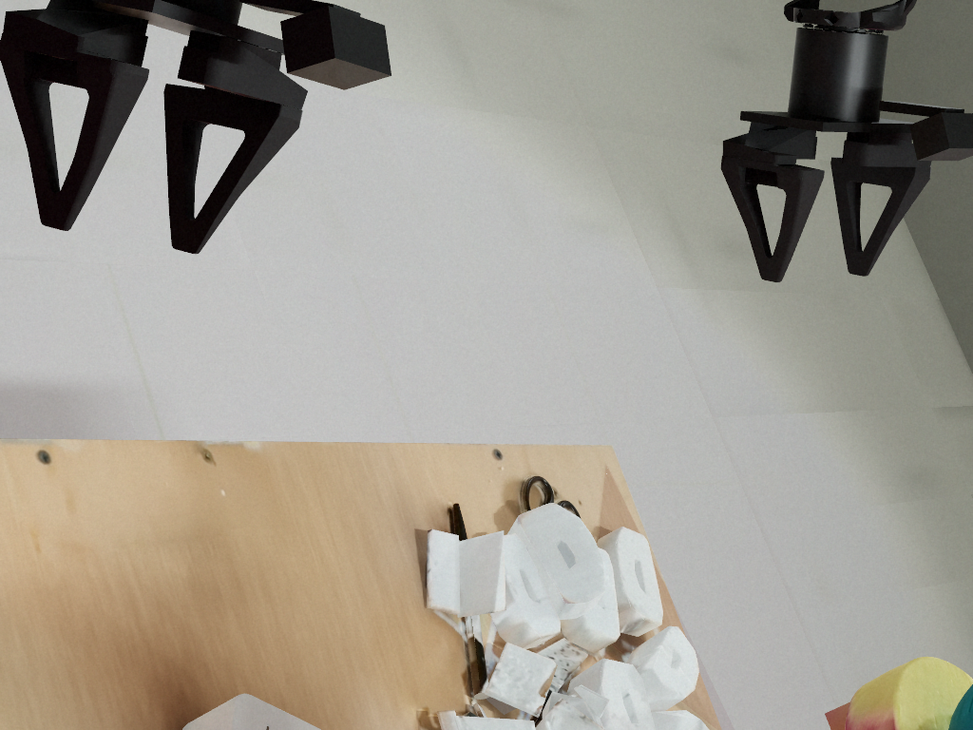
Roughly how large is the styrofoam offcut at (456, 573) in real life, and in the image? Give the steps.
Actual size ≈ 4.8 cm
Edges: (426, 573), (505, 573)
Apparent size = 505 - 426 = 79 px
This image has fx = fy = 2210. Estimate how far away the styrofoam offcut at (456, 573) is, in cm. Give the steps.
Depth = focal length * actual size / apparent size = 2210 * 4.8 / 79 = 134.3 cm
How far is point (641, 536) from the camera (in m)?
1.526
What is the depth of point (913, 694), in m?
0.943
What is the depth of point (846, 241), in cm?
143.7
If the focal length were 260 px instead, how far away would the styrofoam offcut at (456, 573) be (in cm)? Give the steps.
Depth = focal length * actual size / apparent size = 260 * 4.8 / 79 = 15.8 cm
